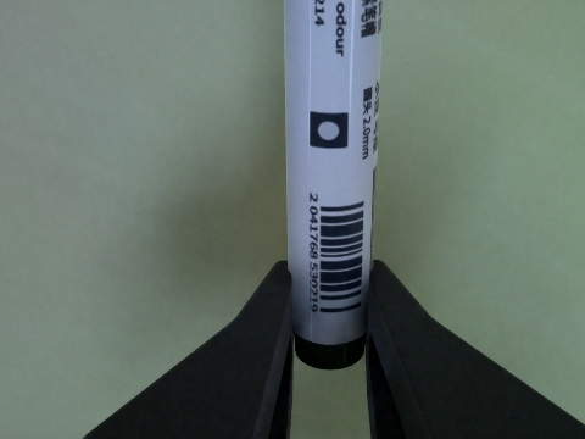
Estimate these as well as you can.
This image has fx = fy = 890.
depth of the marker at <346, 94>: 13.9 centimetres.
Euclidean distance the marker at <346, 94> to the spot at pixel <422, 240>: 19.9 centimetres.
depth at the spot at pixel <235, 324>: 13.4 centimetres.
